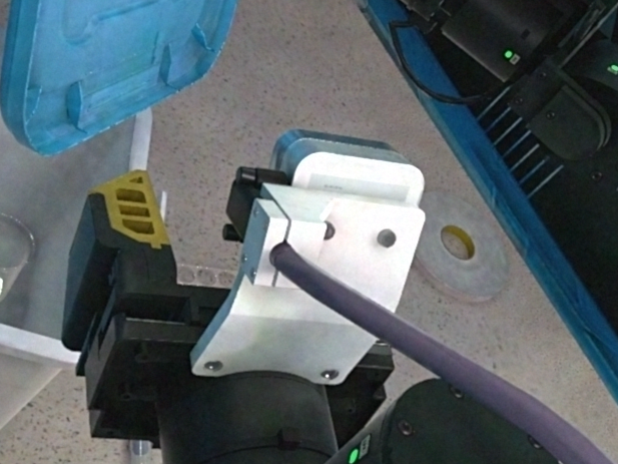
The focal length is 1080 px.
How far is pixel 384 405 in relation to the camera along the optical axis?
3.065 ft

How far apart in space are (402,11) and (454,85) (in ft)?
0.388

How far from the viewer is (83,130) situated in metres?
0.553

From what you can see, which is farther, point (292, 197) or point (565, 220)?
point (565, 220)

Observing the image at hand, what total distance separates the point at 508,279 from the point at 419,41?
34.2 cm

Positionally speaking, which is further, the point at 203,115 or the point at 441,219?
the point at 441,219

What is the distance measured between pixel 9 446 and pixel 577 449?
0.579 m

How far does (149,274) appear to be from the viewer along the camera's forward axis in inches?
13.48

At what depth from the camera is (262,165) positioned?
1027 millimetres

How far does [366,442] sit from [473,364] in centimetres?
3.3

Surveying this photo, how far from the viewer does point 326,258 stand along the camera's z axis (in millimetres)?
318

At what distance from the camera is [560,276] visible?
3.971 feet

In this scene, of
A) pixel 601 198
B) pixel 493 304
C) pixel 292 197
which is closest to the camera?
pixel 292 197

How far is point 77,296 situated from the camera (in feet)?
1.214

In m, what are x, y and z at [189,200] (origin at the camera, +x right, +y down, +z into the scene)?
(-0.105, -0.027, 0.954)

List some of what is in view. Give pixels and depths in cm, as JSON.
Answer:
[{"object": "tape roll", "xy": [462, 283], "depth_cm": 105.9}]

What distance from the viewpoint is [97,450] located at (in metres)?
0.772

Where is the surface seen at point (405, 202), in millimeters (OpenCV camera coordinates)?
(29, -9, 325)
